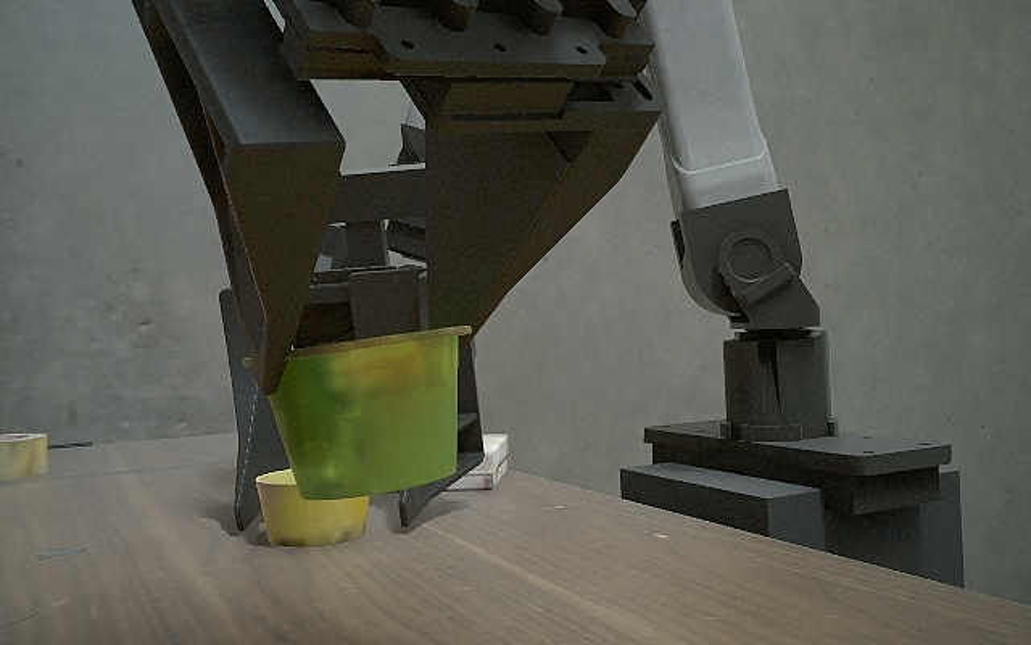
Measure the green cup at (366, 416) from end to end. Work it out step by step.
Real size ≈ 4.3 cm
Edge pixels: (278, 429), (457, 404)
Size in pixels = sqrt((457 - 278)^2 + (429 - 404)^2) = 181 px
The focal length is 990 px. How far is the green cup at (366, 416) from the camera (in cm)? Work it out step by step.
Distance = focal length * real size / size in pixels = 990 * 4.3 / 181 = 23.5 cm
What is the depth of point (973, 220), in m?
1.417
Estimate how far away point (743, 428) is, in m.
0.577
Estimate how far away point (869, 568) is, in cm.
35.3
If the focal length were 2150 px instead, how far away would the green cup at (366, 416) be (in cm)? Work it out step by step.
Distance = focal length * real size / size in pixels = 2150 * 4.3 / 181 = 51.1 cm
